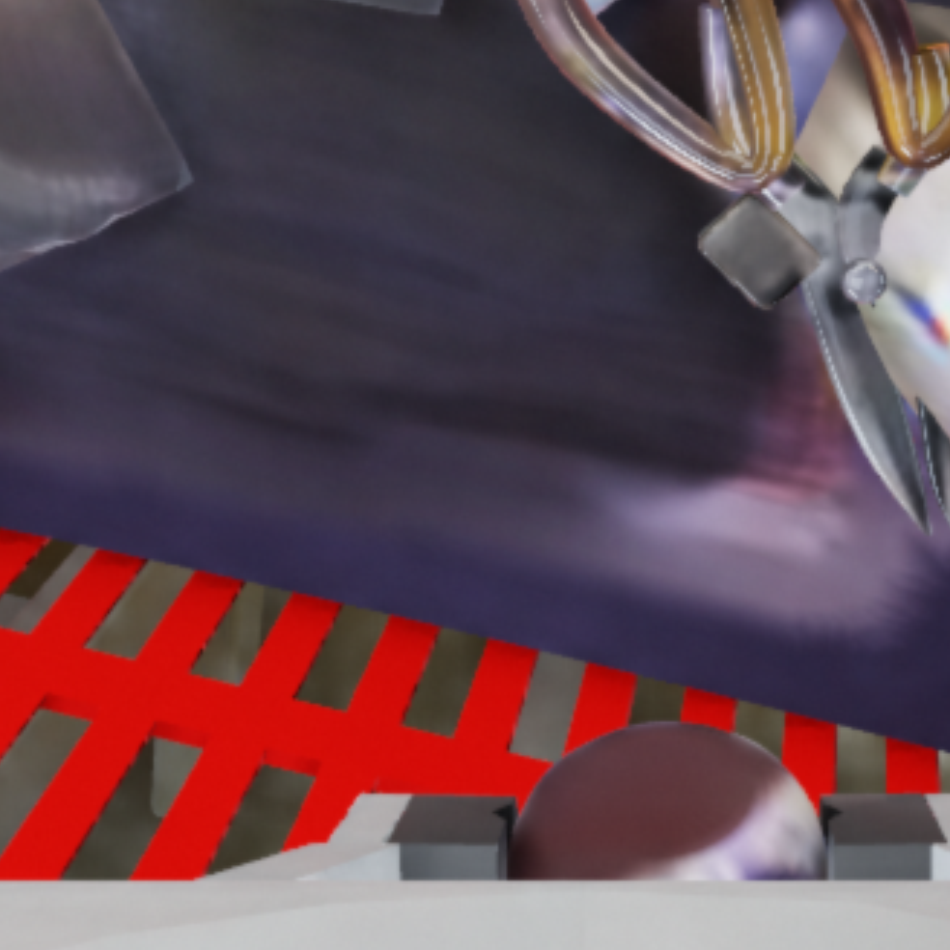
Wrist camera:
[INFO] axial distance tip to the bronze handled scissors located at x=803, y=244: 19.5cm
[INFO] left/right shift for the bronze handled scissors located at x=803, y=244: right by 2.7cm
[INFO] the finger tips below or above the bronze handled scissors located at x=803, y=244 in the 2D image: below
